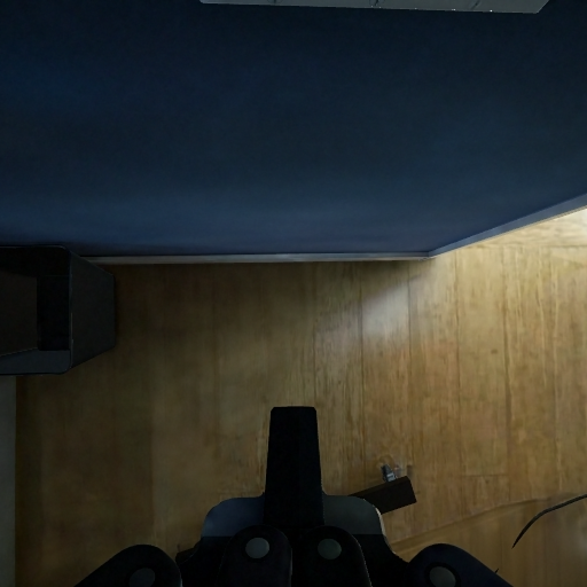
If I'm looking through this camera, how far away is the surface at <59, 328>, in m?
I'd say 1.283 m.
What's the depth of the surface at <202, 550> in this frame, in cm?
The camera is 8.8 cm from the surface at <202, 550>.
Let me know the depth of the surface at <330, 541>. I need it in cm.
It's roughly 8.3 cm from the lens.
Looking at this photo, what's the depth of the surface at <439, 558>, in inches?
That's 3.1 in.
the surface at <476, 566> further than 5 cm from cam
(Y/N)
Y
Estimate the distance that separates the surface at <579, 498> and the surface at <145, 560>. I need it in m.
That's roughly 1.593 m.
